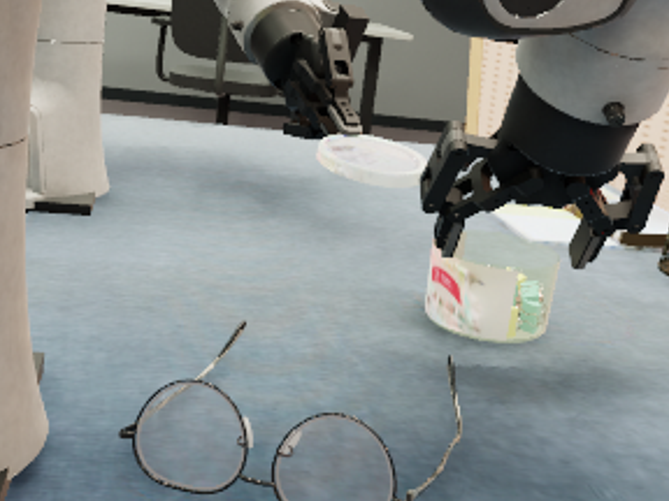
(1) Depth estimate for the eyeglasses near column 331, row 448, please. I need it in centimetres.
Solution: 42.5
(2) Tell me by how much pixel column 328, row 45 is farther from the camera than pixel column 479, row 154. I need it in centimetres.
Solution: 32.5
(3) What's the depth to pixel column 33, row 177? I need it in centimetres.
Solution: 84.3
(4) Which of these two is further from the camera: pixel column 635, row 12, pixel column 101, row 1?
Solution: pixel column 101, row 1
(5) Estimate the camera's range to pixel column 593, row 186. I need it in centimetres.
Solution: 58.6
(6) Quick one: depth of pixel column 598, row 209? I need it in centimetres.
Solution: 59.3
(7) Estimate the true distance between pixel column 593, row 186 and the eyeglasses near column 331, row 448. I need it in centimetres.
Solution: 26.0
